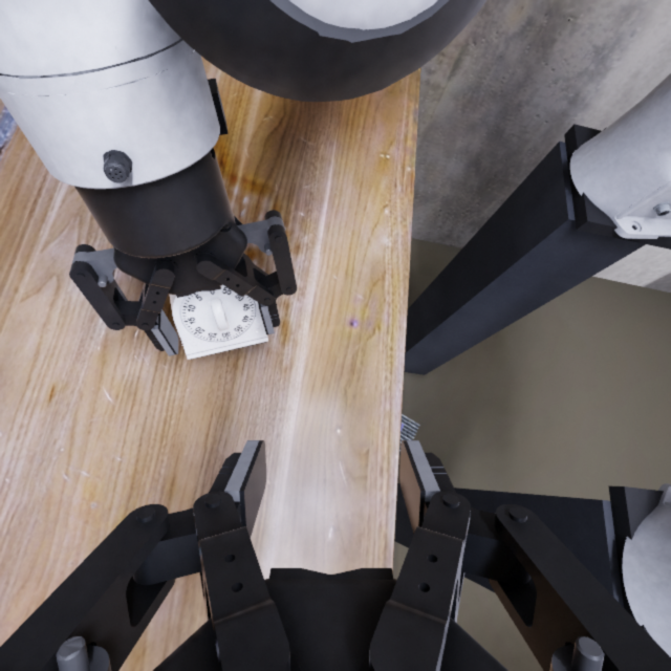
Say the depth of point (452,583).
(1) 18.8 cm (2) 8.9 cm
2

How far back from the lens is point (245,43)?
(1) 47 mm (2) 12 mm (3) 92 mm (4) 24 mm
3

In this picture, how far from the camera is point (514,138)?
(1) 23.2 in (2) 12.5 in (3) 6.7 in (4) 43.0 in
4

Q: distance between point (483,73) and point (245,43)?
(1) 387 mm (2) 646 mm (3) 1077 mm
3

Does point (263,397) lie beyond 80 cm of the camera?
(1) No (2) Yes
1

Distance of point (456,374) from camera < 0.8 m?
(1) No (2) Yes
1

